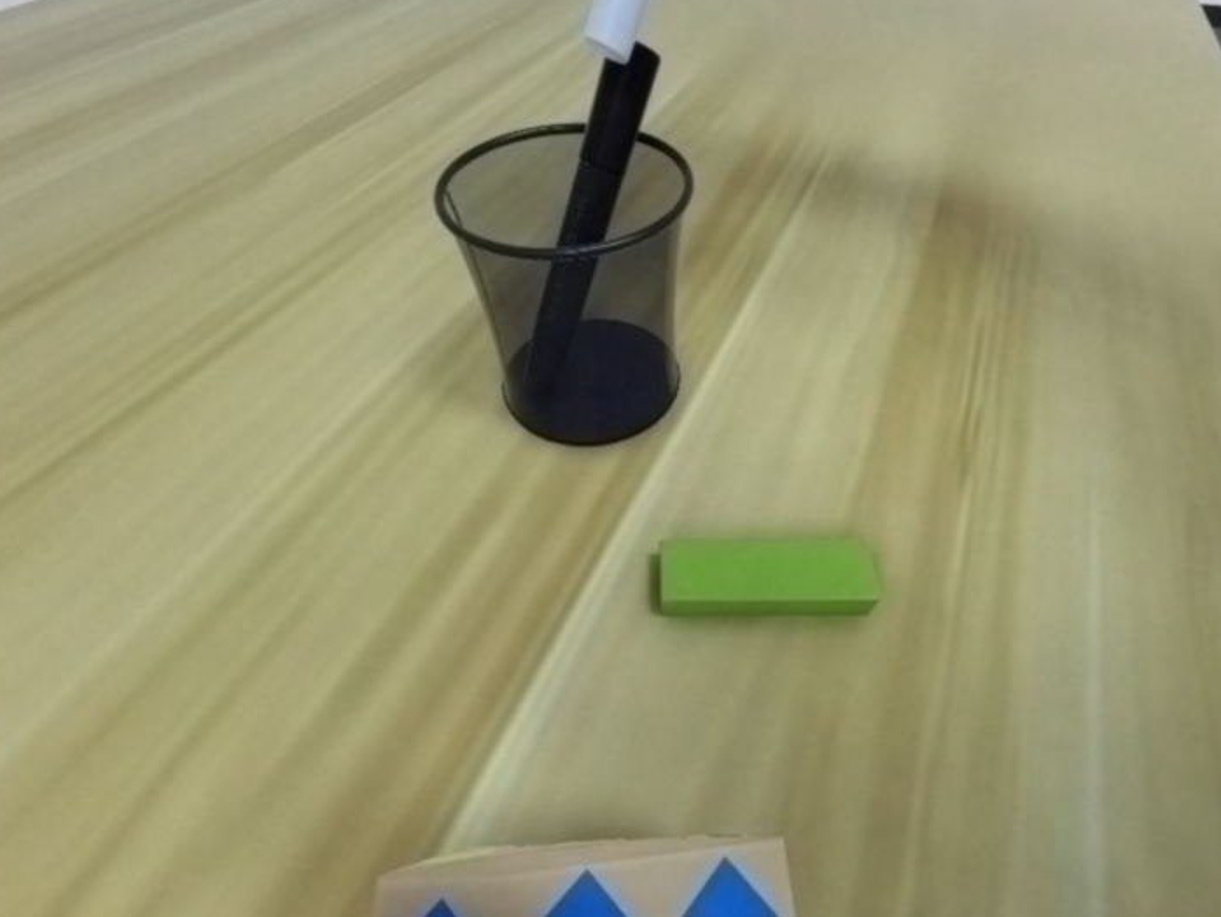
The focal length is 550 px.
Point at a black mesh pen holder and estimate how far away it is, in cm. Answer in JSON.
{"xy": [590, 380], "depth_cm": 21.1}
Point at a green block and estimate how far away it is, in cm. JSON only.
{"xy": [725, 571], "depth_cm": 18.8}
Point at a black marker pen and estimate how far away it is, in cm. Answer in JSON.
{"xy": [578, 224], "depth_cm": 20.7}
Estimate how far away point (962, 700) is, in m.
0.177
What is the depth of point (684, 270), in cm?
31.2
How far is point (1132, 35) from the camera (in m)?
0.509
